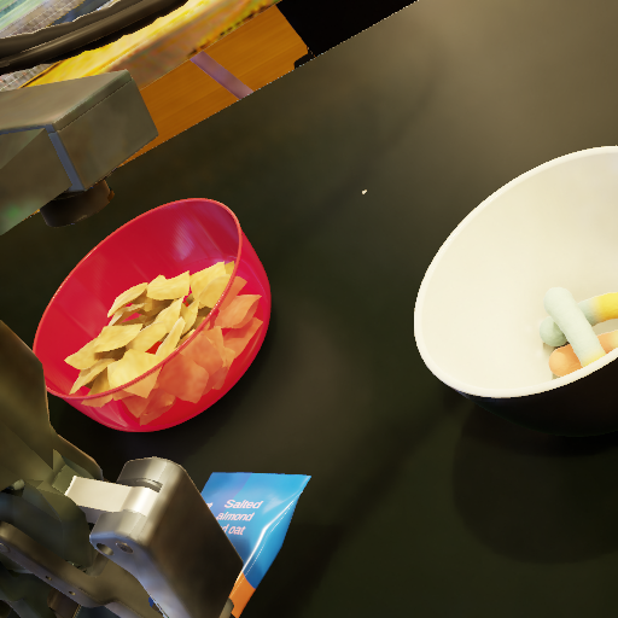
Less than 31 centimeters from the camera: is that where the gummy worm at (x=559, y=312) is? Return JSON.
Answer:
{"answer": false}
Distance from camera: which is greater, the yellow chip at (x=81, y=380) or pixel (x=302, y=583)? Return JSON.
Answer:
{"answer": "yellow chip at (x=81, y=380)"}
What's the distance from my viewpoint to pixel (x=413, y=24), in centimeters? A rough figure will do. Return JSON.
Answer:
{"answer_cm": 91}
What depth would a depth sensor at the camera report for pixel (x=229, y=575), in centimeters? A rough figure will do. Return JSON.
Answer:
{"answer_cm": 53}
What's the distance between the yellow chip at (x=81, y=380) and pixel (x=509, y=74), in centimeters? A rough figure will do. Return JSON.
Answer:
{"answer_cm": 25}
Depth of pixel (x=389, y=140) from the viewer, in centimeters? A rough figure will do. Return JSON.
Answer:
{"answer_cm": 85}
